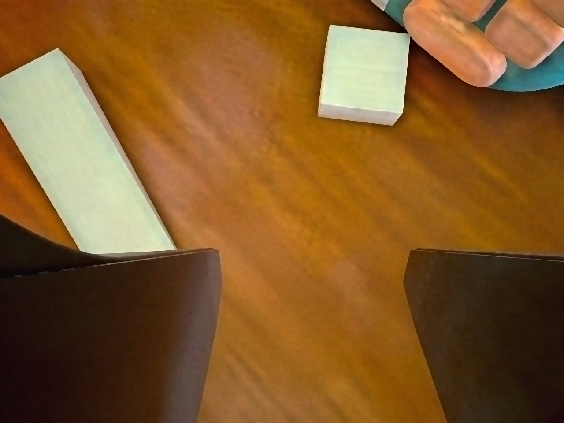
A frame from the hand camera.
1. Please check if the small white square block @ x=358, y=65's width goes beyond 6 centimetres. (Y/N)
N
